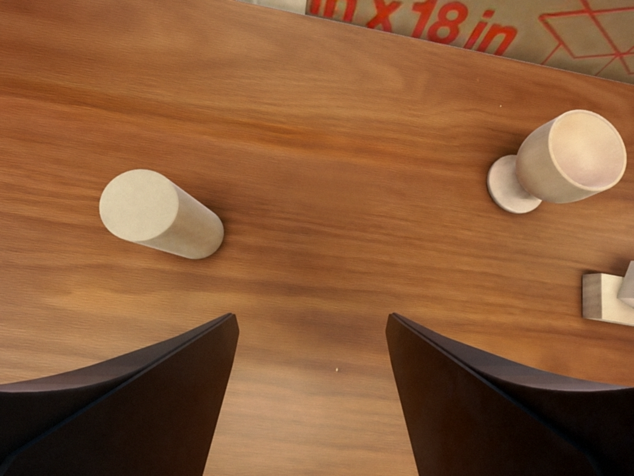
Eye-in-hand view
Q: would 110 mm of forward travel leave the gripper short of the rectangular wooden block located at 598,306
(Y/N)
A: N
Q: How far left/right must the TCP travel to sit in line with the rectangular wooden block located at 598,306 (mm)?
A: 180 mm right
Q: whats the distance gripper tips -> the wooden cylinder block located at 151,202
In mm, please.
A: around 84 mm
Q: What's the sideways correction so the jaws line up with the spot at 496,138 (mm)?
A: 130 mm right
Q: Relative to the hand, does the wooden goblet cup located at 568,164 fall on the left or right?
A: right
Q: Under 300 mm from my fingertips to the spot at 436,58? (Y/N)
A: Y
Q: In which direction and by how much should the end effector translate sideways to align with the spot at 26,72 (mm)?
A: 176 mm left
